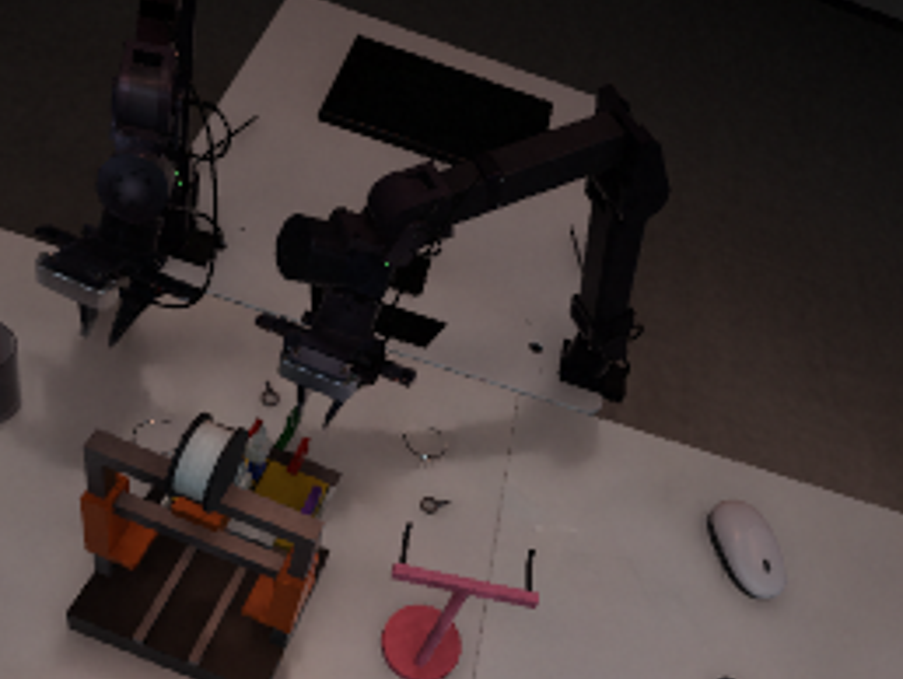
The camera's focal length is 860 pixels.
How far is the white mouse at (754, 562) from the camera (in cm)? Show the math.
Physical size ≈ 13.1 cm
Endpoints: (723, 500), (772, 597)
Size in pixels = sqrt((772 - 723)^2 + (597 - 500)^2) = 109 px
Distance = focal length * physical size / size in pixels = 860 * 13.1 / 109 = 103.4 cm
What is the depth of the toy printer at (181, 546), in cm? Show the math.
Physical size ≈ 21.1 cm
Endpoints: (84, 530), (321, 569)
Size in pixels = sqrt((321 - 84)^2 + (569 - 530)^2) = 240 px
Distance = focal length * physical size / size in pixels = 860 * 21.1 / 240 = 75.6 cm
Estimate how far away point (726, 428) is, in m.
2.36
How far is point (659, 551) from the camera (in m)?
1.06
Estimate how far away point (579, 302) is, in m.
1.10
